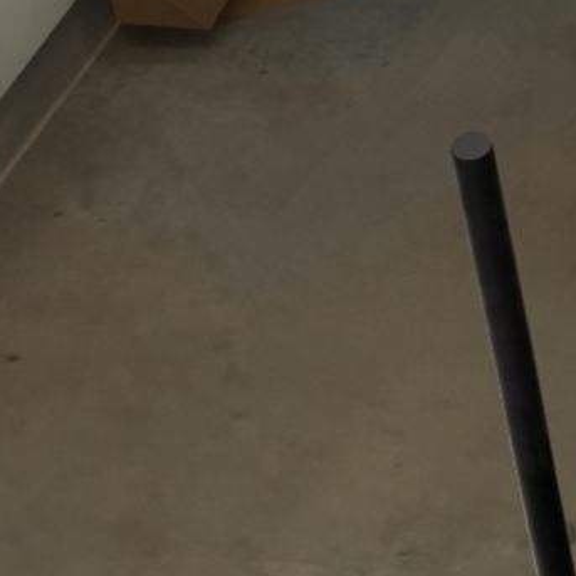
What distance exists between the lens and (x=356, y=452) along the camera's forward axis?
403.4 cm

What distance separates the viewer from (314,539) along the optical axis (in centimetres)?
395.4

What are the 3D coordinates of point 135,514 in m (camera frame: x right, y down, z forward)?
(-0.176, 0.261, 4.033)

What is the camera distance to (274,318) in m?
4.209

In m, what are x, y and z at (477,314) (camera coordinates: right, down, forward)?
(0.225, 0.032, 4.149)

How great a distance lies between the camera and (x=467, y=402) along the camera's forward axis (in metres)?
4.055

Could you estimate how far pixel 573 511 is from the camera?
3.910m

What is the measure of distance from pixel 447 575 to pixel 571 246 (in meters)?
0.514

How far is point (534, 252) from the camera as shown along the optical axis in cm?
420.2

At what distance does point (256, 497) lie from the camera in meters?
4.015

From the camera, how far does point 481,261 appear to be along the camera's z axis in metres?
2.252

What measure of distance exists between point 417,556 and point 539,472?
1.519 metres

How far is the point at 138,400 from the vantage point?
4.157m

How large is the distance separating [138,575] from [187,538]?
0.072 meters

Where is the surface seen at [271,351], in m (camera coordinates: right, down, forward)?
(-0.020, 0.076, 4.171)
